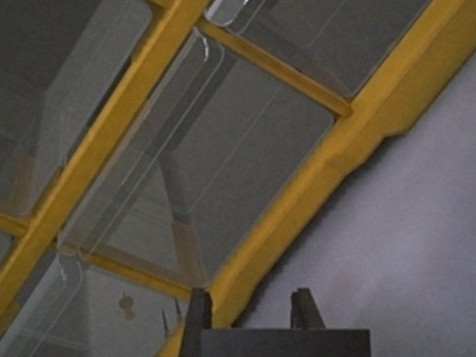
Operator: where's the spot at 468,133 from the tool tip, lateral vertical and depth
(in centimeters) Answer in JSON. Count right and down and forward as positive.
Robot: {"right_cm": 8.8, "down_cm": -5.7, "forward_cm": 4.1}
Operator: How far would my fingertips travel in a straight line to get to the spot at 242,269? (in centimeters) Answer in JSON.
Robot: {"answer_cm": 8.1}
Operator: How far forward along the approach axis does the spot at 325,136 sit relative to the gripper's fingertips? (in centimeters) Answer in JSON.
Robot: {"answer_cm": 7.8}
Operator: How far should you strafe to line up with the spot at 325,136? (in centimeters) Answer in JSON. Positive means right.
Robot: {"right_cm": 3.8}
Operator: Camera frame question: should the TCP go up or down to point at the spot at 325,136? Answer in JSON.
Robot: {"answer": "up"}
